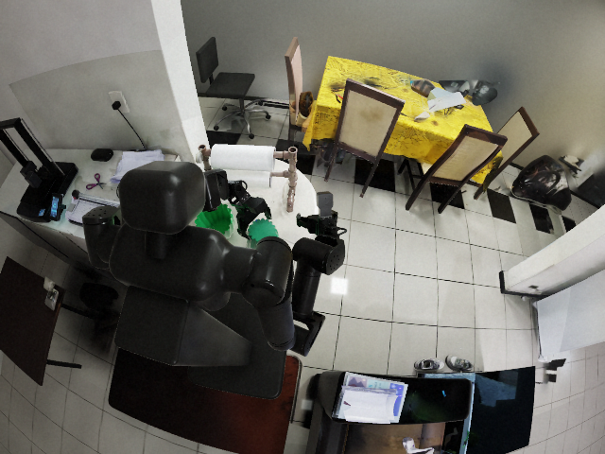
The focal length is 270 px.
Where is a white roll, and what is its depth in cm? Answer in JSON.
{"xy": [259, 154], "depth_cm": 95.5}
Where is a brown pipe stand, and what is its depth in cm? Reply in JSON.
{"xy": [291, 151], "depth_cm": 98.2}
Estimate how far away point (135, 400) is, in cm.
139.0
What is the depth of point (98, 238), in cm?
51.5
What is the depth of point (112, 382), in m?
1.42
